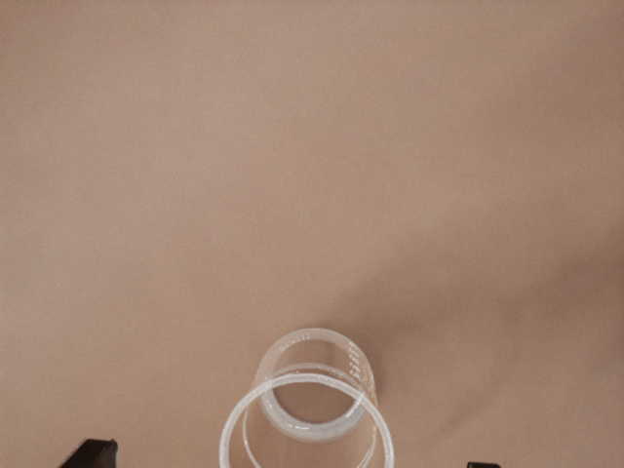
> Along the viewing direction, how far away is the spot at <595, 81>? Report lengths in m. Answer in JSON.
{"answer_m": 0.209}
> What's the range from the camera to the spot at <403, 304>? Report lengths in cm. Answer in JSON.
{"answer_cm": 22.2}
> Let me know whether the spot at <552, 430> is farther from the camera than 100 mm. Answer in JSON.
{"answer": true}
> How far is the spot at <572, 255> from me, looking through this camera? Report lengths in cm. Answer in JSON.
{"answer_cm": 21.7}
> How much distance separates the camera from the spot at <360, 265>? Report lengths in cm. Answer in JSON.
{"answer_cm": 22.1}
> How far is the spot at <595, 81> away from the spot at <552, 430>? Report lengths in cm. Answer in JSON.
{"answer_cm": 12.8}
